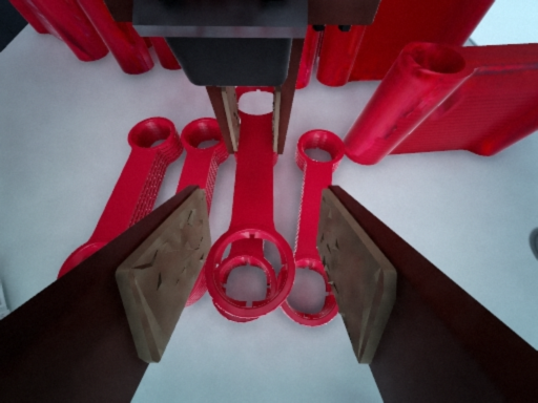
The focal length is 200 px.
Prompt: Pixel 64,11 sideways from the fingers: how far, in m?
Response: Left: 0.216 m

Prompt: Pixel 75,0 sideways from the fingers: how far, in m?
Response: Left: 0.211 m

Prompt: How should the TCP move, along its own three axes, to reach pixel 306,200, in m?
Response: Right: 0.028 m; down: 0.024 m; forward: 0.074 m

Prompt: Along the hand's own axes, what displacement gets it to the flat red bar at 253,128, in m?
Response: Left: 0.008 m; up: 0.026 m; forward: 0.072 m

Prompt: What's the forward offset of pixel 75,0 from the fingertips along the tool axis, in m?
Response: ~0.227 m

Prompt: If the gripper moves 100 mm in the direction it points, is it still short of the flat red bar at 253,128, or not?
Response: No

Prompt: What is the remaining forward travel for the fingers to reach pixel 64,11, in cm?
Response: ~21.5 cm

